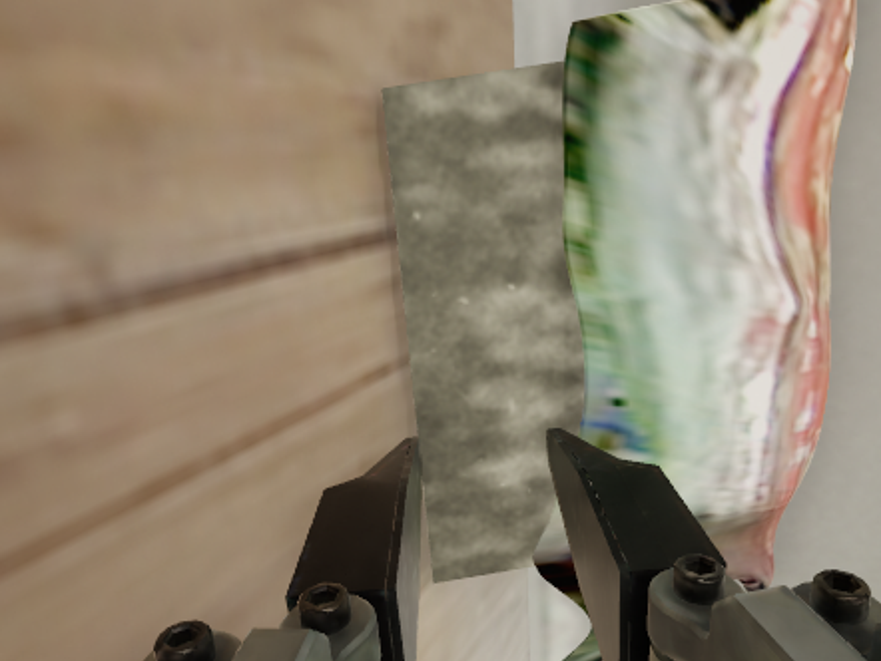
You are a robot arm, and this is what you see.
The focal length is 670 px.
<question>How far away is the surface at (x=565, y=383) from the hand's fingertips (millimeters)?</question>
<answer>21</answer>
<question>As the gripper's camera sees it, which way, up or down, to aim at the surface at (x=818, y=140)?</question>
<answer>up</answer>
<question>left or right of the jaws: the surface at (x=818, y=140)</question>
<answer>right</answer>
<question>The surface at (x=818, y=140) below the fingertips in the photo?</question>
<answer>no</answer>
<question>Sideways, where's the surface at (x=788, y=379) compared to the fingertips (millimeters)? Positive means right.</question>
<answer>69</answer>
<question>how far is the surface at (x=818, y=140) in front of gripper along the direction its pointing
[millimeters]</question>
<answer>20</answer>
